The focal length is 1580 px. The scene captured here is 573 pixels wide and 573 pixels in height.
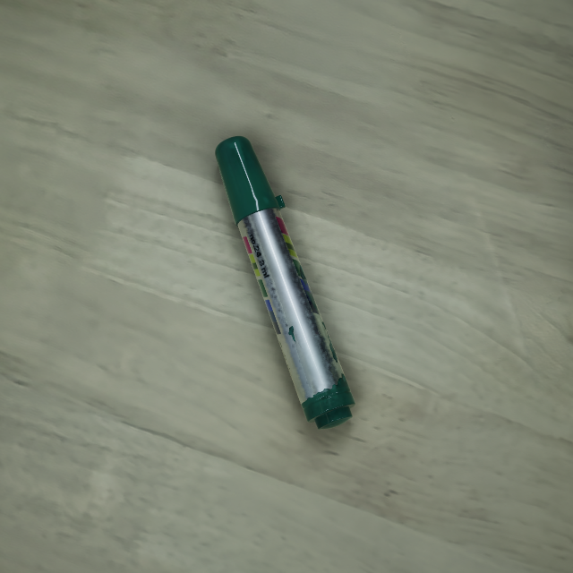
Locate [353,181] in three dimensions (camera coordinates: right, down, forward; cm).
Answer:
(2.6, -4.2, 62.5)

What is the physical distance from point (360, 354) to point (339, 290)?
0.03 m

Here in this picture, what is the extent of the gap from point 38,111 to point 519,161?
0.19 m

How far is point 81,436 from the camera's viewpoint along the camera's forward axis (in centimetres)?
60.6

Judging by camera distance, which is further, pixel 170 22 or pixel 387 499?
pixel 170 22

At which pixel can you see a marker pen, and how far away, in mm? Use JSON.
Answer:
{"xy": [296, 312], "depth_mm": 594}

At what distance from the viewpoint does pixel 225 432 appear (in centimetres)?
60.5

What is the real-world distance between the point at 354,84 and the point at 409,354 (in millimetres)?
112

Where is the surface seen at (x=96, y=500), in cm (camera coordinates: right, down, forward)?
(-7.2, 8.1, 60.0)

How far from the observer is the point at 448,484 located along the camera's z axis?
59.8 cm

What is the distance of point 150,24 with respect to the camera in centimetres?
64.1

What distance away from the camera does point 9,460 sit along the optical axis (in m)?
0.60

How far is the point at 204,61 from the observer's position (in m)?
0.64

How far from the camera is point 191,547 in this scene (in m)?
0.60

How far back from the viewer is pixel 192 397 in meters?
0.61

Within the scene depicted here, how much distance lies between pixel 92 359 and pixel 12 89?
11.6 centimetres
